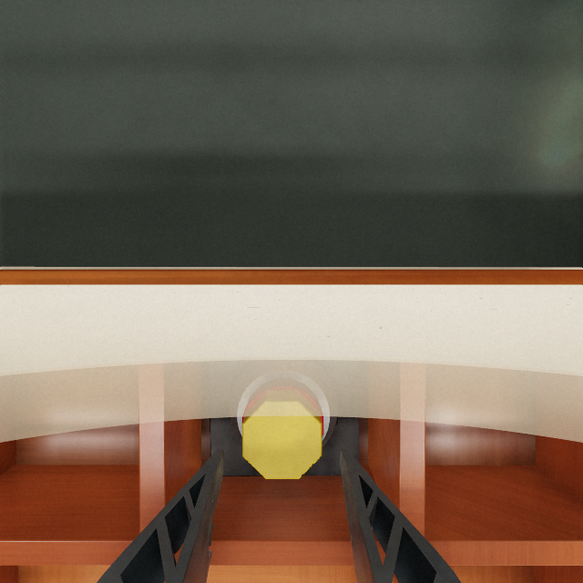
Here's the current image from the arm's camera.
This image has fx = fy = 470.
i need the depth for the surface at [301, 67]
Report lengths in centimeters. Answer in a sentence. The picture puts the surface at [301, 67] at a depth of 31.4 cm.
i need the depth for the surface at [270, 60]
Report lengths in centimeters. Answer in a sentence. The picture puts the surface at [270, 60] at a depth of 31.4 cm.
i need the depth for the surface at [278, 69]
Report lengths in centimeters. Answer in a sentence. The picture puts the surface at [278, 69] at a depth of 31.4 cm.
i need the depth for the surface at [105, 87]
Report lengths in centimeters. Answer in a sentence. The picture puts the surface at [105, 87] at a depth of 31.4 cm.
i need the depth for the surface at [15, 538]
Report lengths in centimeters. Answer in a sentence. The picture puts the surface at [15, 538] at a depth of 12.0 cm.
